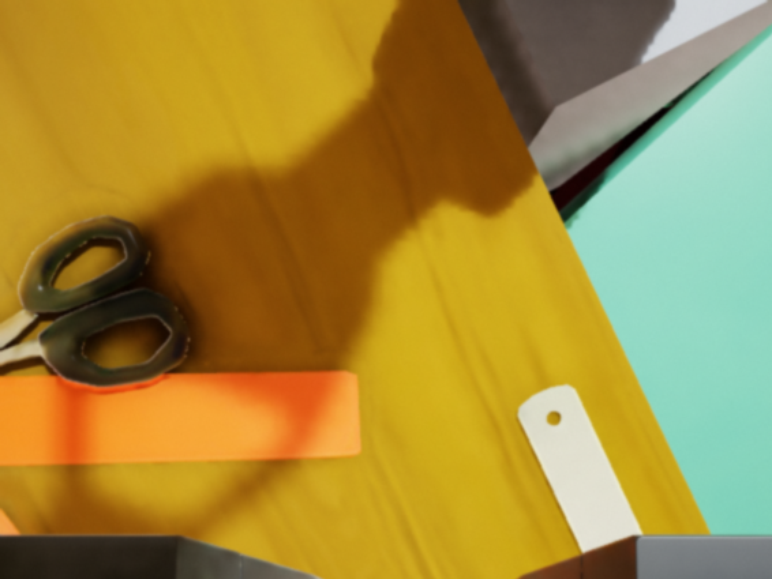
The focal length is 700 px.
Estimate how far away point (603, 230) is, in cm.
57.6
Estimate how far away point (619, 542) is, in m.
0.088
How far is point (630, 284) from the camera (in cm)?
58.0
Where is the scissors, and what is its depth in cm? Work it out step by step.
Pixel: (63, 349)
Endpoints: (81, 307), (107, 386)
Span in the image = √((107 - 81)² + (386 - 307)²) = 83 px
Actual span ≈ 3.4 cm
Depth = focal length · actual span / span in the image = 700 · 3.4 / 83 = 28.7 cm
